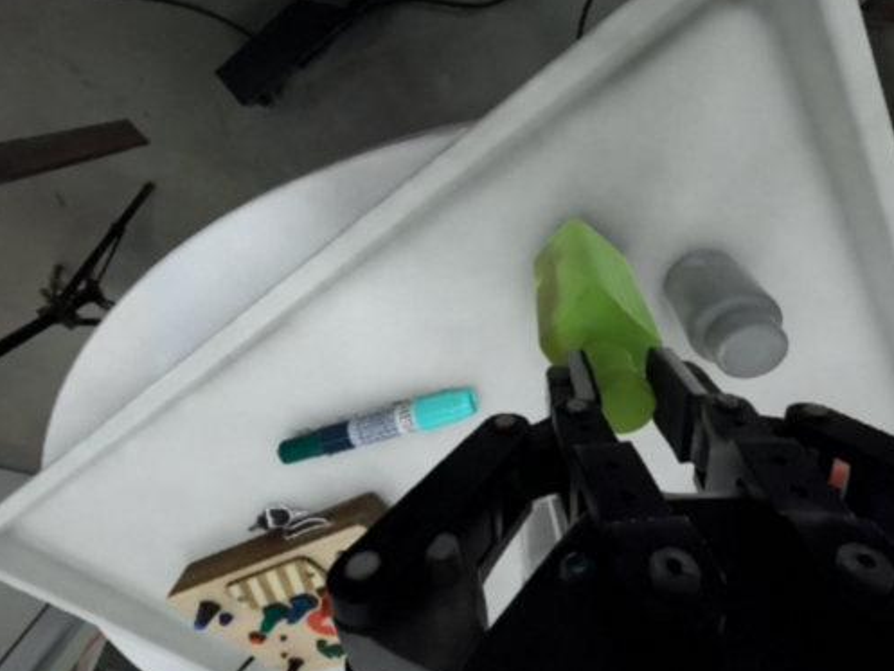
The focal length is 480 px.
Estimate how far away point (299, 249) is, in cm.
26.5
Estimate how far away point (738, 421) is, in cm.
11.3
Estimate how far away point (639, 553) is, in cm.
6.9
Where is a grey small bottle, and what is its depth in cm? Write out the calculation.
Pixel: (738, 342)
Edge pixels: (691, 346), (758, 284)
Span in the image = sqrt((758 - 691)^2 + (346 - 284)^2) = 91 px
Real span: about 4.2 cm
Distance = focal length * real span / span in the image = 480 * 4.2 / 91 = 22.2 cm
